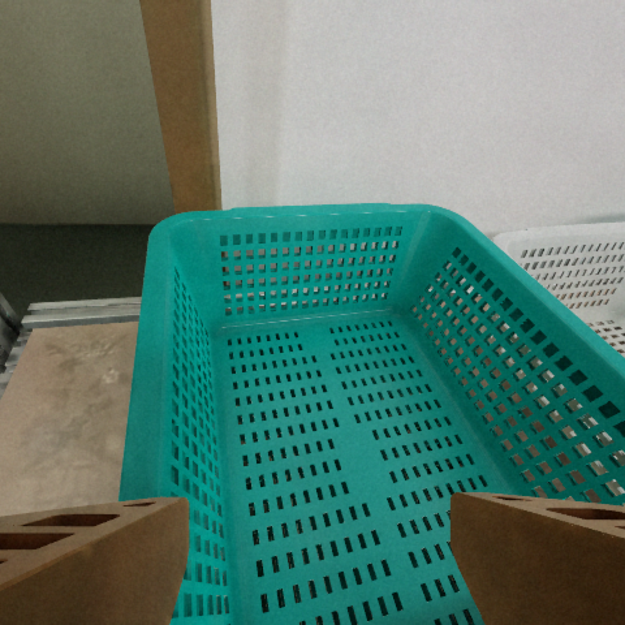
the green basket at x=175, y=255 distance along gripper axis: 0.165 m
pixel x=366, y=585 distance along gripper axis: 0.113 m
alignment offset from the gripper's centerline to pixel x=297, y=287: right: 0.004 m, then up: 0.075 m
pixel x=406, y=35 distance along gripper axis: 0.214 m
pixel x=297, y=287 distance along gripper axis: 0.231 m
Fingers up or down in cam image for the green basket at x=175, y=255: up
